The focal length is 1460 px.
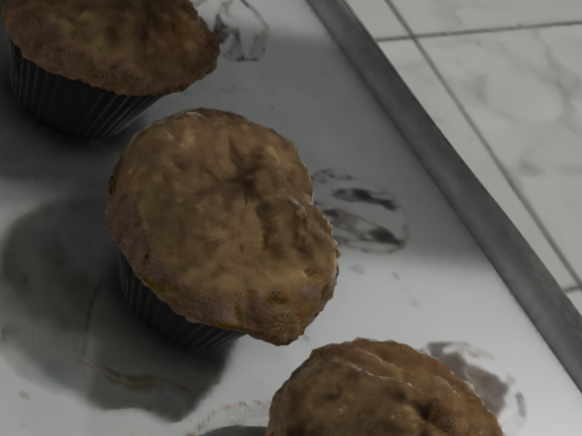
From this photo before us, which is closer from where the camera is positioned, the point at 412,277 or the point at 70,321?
the point at 70,321

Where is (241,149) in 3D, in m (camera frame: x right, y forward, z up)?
(-0.016, 0.480, 0.023)

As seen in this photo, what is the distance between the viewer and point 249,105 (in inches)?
22.54

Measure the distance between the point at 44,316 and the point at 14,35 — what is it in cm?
9.6

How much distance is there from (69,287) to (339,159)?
14.1 cm

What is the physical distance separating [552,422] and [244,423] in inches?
4.91

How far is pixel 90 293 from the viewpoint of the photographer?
480 mm

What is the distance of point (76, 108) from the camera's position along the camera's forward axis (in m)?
0.502

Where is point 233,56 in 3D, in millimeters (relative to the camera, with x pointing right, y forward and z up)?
(-23, 587, 65)

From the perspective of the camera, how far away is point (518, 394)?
534 mm

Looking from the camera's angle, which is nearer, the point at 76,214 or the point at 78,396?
the point at 78,396

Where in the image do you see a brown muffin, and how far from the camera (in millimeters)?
[152,43], 492 millimeters

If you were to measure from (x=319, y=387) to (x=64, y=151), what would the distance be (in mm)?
148

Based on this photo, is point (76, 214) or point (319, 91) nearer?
point (76, 214)

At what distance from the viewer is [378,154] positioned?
586 mm

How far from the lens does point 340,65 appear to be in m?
0.612

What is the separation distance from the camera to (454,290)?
554mm

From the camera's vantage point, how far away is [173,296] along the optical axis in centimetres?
44.5
